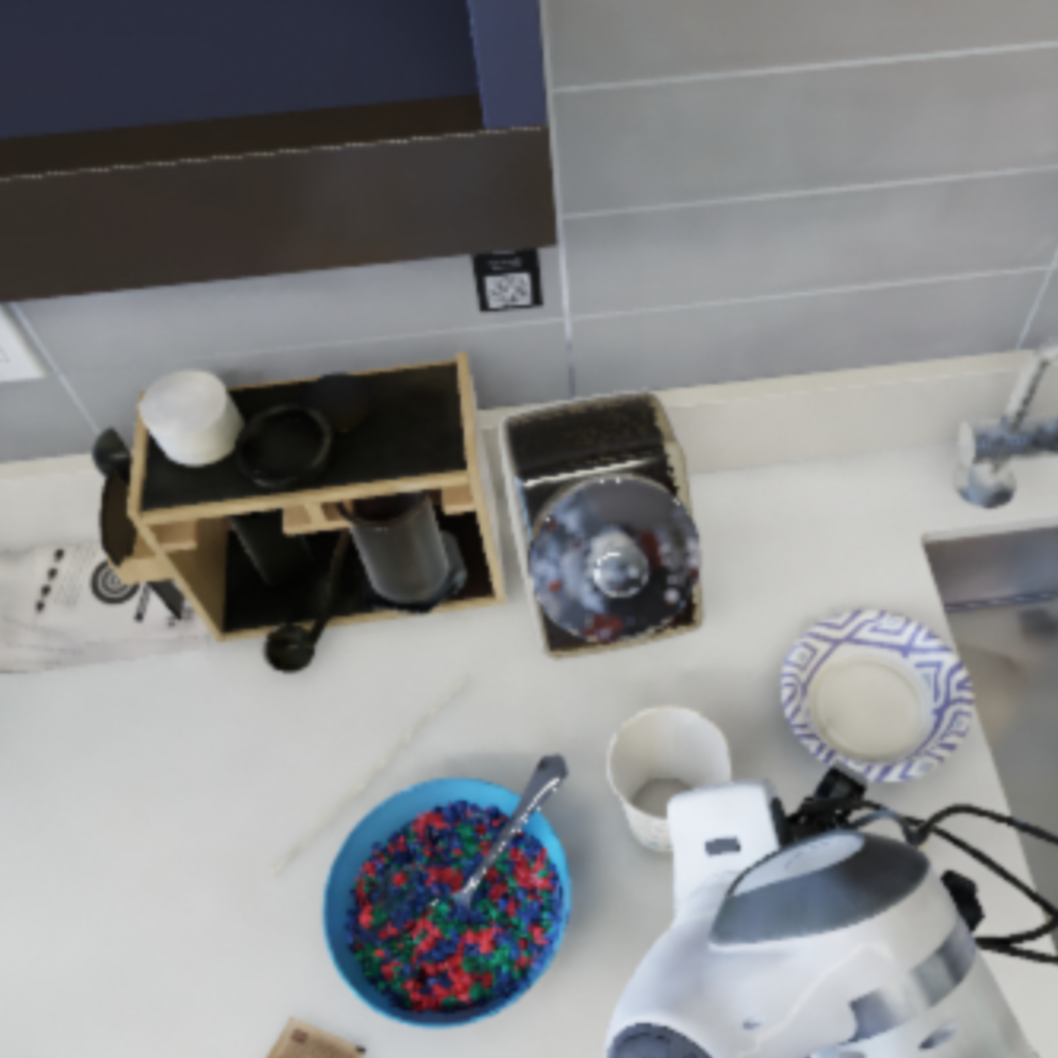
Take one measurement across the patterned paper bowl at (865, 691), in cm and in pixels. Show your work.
True span ≈ 14.9 cm
Opposite edges: (810, 629), (943, 762)
Apparent span = √((943 − 810)² + (762 − 629)²) = 188 px
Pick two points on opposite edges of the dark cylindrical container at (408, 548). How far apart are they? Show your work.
True span ≈ 8.8 cm
Opposite edges: (356, 565), (453, 535)
Apparent span = √((453 − 356)² + (565 − 535)²) = 102 px
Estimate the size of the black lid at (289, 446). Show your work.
True span ≈ 7.2 cm
Opposite edges: (235, 446), (330, 446)
Apparent span = 330 − 235 = 95 px
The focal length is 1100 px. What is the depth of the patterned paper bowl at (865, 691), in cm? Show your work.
Depth = focal length × true span / apparent span = 1100 × 14.9 / 188 = 87.2 cm
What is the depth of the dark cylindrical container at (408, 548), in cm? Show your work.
Depth = focal length × true span / apparent span = 1100 × 8.8 / 102 = 94.9 cm
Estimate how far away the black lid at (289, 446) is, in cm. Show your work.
Depth = focal length × true span / apparent span = 1100 × 7.2 / 95 = 83.4 cm
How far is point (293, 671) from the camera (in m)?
0.926
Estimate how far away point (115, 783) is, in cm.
89.5
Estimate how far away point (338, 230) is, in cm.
35.0
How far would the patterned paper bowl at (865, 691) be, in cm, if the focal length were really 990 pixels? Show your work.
Depth = focal length × true span / apparent span = 990 × 14.9 / 188 = 78.5 cm
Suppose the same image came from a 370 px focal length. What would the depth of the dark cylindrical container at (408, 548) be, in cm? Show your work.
Depth = focal length × true span / apparent span = 370 × 8.8 / 102 = 31.9 cm
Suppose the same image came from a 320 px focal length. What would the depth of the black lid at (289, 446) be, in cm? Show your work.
Depth = focal length × true span / apparent span = 320 × 7.2 / 95 = 24.3 cm
